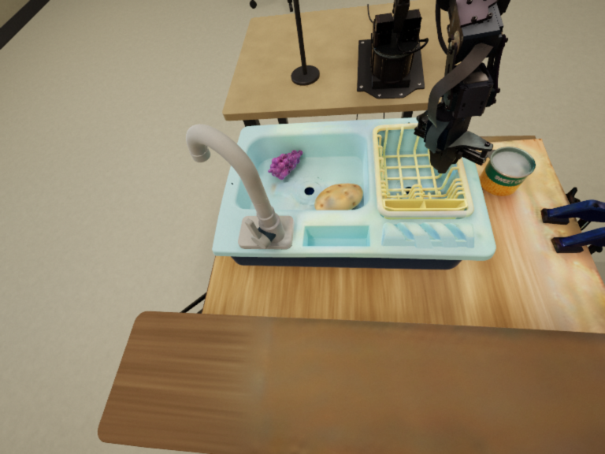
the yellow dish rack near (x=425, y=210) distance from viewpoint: 40.9 cm
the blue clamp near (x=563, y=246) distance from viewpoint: 43.7 cm
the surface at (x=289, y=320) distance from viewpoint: 35.2 cm
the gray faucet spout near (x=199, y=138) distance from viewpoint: 28.4 cm
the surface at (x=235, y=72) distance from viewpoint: 83.4 cm
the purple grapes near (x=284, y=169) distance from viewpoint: 52.7 cm
